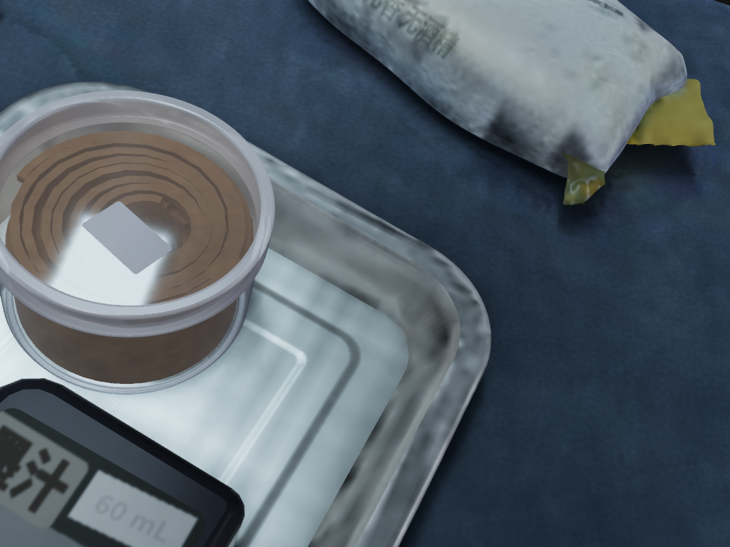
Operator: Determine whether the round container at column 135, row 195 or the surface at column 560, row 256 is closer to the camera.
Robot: The round container at column 135, row 195, by the look of it.
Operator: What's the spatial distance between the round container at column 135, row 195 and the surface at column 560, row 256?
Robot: approx 175 millimetres
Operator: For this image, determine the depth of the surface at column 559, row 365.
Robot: Looks like 308 millimetres.
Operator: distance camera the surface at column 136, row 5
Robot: Its depth is about 361 millimetres.
